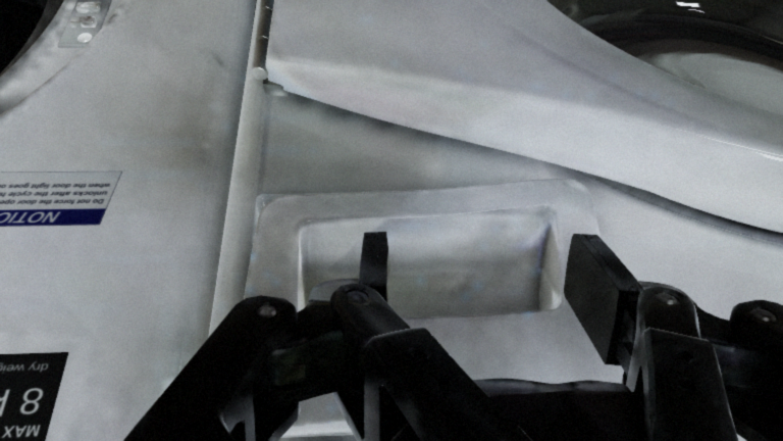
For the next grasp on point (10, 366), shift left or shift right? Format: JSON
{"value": "left"}
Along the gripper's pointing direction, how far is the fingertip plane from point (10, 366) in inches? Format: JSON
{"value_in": 0.9}
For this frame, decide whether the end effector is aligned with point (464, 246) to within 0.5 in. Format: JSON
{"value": false}
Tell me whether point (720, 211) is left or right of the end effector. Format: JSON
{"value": "right"}
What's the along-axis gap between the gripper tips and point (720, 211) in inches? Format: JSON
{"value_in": 2.5}
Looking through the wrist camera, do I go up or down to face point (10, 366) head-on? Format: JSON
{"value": "down"}
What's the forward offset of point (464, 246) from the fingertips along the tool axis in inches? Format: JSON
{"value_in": 2.2}
